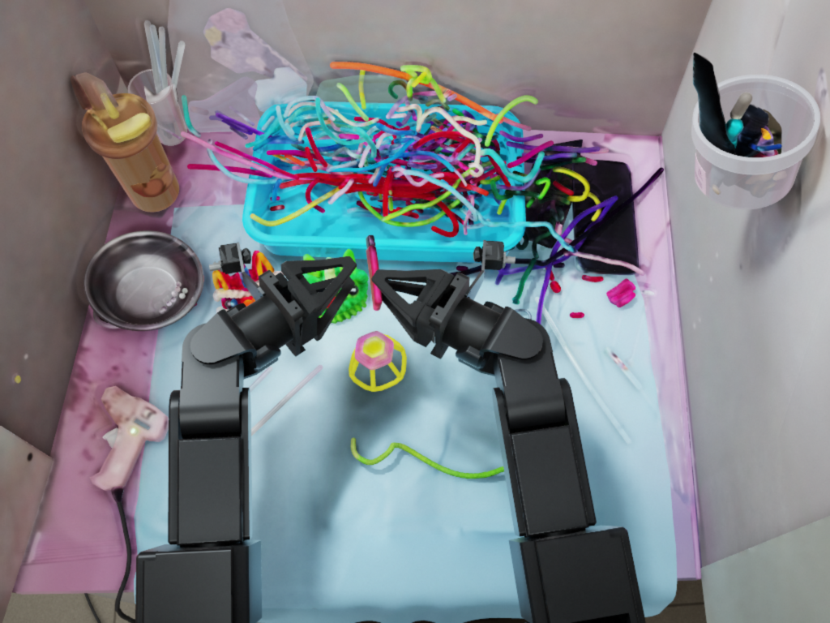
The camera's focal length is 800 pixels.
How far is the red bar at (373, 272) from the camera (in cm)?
92.6
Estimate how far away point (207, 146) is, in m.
1.07
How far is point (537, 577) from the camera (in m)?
0.75
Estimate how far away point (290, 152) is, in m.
1.09
